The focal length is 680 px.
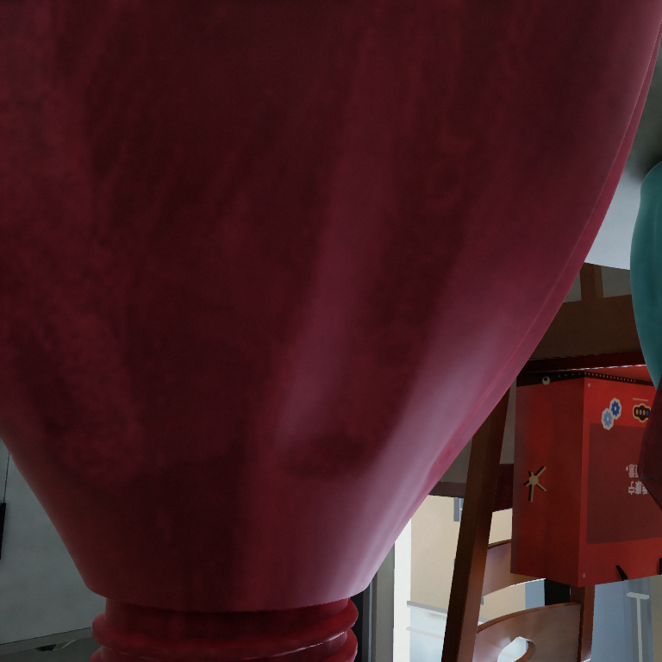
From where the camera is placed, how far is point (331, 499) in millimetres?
53

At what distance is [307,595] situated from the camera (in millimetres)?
57

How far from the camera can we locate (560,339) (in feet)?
2.942

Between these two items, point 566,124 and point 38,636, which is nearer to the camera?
point 566,124

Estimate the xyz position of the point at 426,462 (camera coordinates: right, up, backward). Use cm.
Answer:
(0.8, -1.1, -5.7)

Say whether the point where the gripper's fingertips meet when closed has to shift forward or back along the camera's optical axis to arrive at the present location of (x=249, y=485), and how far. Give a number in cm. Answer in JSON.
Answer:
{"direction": "back", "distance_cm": 1.9}

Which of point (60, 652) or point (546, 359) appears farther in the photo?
point (60, 652)

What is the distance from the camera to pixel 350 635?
6.8cm

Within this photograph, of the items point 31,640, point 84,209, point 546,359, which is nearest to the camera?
point 84,209

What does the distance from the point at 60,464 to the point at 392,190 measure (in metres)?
0.033

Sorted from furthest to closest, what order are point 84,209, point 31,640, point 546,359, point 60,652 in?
point 60,652 → point 31,640 → point 546,359 → point 84,209

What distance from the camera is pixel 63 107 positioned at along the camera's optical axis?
4.0cm

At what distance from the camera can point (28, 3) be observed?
3.9 centimetres

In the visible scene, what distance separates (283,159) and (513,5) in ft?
0.058

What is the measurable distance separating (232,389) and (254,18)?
23 mm

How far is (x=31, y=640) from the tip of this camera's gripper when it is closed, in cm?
141.3

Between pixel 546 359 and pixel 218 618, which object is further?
pixel 546 359

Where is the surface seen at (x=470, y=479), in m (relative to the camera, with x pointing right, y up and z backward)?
(0.194, -0.207, -0.942)

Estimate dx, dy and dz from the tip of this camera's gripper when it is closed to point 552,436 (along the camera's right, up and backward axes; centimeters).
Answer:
(30.7, -14.0, -85.4)

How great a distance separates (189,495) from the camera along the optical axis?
0.050 metres

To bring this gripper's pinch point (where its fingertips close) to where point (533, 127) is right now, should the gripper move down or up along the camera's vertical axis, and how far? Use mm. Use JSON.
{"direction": "up", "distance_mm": 18}

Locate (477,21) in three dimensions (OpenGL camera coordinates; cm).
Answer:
(0.9, 1.9, -4.2)

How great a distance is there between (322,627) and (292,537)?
1.3 cm

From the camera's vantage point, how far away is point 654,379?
0.263m

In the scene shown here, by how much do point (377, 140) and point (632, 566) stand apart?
3.512ft

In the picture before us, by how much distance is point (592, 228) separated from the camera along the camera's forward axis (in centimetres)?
6.4

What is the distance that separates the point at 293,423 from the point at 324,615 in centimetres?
2.3
